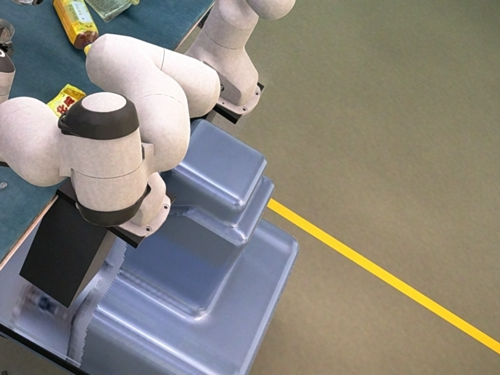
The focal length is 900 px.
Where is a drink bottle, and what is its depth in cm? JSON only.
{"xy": [71, 22], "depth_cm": 213.0}
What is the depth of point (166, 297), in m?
2.25
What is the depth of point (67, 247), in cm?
198.0
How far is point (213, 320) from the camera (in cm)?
227.6
